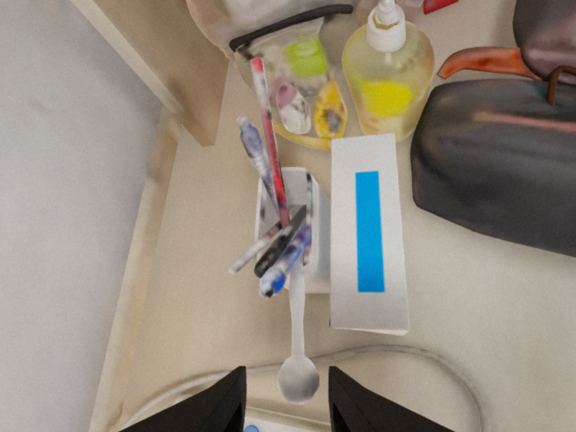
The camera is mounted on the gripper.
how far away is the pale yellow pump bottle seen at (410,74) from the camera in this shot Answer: 11.6 inches.
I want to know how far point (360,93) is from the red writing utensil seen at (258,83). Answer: 4.3 inches.
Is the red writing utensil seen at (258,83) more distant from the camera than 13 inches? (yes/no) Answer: No.
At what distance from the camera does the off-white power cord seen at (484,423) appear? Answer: 10.7 inches.
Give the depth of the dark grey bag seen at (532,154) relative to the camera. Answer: 9.5 inches.
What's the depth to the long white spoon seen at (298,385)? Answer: 5.4 inches.
